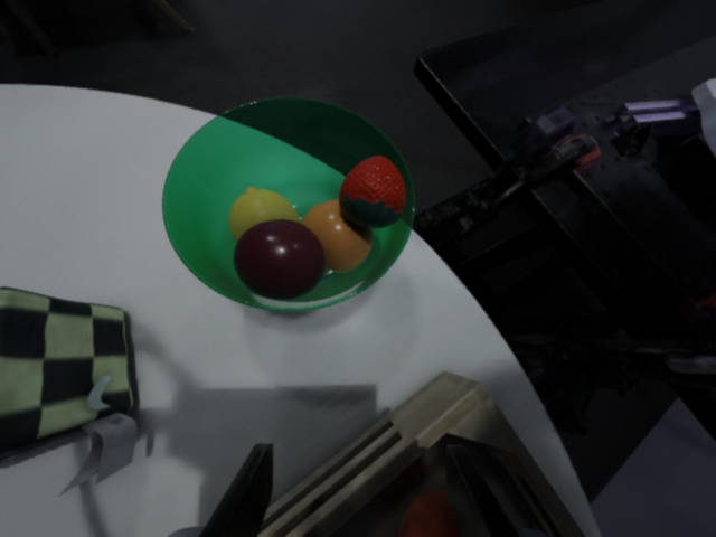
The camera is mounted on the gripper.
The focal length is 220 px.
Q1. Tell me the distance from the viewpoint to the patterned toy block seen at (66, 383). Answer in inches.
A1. 4.8 inches.

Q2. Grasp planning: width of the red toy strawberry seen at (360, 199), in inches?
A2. 1.7 inches.

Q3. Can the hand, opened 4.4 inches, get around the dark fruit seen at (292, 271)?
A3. Yes.

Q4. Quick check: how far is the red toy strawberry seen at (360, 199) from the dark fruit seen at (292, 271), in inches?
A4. 2.3 inches.

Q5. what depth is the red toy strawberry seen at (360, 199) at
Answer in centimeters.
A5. 13.0 centimeters.

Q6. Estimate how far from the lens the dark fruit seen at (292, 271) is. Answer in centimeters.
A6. 11.8 centimeters.

